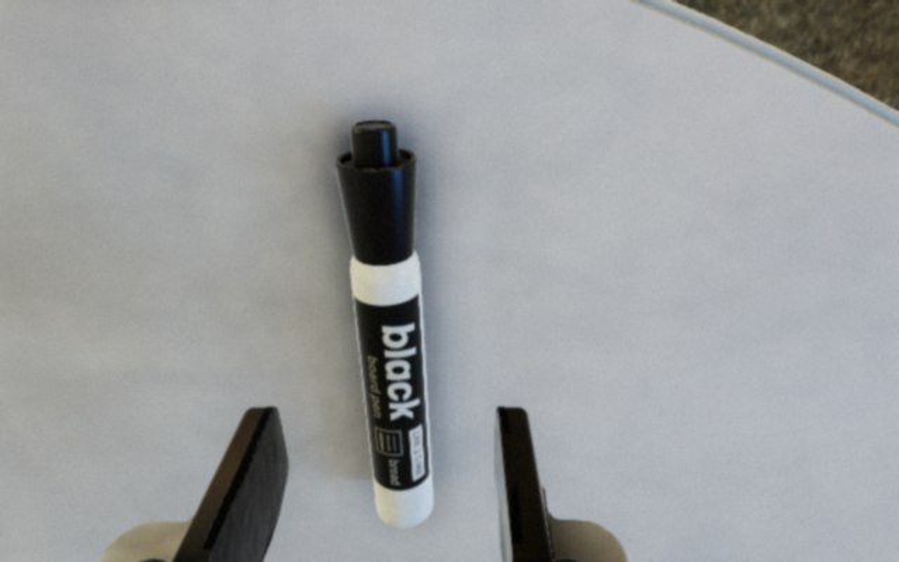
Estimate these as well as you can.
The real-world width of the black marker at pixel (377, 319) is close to 1.7 cm.
